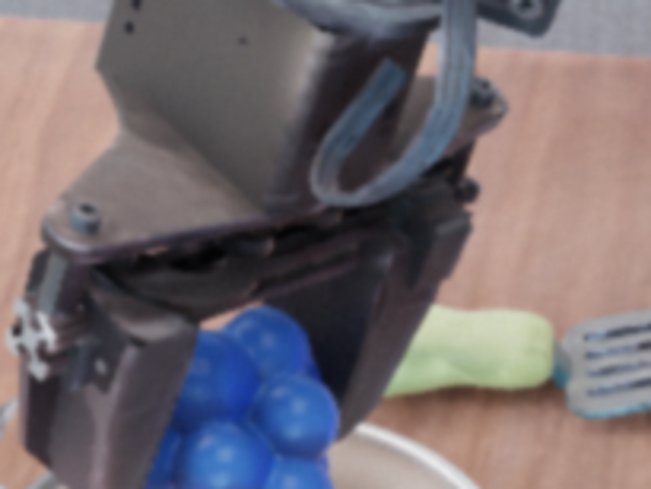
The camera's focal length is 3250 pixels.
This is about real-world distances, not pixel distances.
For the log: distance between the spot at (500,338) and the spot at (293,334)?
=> 11.3cm
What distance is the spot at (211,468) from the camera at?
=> 55.1cm
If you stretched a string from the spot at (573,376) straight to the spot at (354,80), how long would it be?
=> 17.6cm
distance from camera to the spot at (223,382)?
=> 55.4cm
